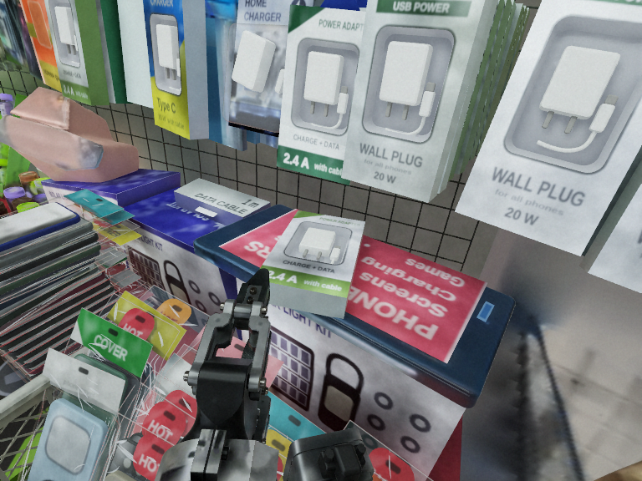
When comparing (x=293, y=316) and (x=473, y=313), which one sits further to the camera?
(x=293, y=316)

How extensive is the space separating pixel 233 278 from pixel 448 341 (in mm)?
312

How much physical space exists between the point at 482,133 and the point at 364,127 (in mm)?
186

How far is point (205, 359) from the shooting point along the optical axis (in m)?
0.188

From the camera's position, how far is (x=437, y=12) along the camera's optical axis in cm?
25.9

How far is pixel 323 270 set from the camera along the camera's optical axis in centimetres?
35.4

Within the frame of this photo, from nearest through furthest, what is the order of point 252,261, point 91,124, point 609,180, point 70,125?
point 609,180, point 252,261, point 70,125, point 91,124

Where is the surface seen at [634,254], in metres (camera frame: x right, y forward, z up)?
(0.246, 0.273, -0.011)

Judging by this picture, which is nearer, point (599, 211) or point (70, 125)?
point (599, 211)

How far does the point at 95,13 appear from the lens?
482mm

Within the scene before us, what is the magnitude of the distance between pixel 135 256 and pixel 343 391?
44.5 cm

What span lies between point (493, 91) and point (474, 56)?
0.512ft

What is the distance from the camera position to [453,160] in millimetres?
342

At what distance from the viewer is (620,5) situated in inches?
9.59

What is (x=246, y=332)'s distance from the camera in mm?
500

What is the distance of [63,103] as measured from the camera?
60.4 centimetres

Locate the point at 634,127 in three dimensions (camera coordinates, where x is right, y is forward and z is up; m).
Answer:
(0.225, 0.250, 0.081)

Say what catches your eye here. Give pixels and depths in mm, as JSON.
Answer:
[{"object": "charger box", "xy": [311, 275], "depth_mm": 346}, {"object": "white basket", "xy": [28, 400], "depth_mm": 363}, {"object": "light blue phone case packet", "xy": [78, 422], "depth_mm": 352}]
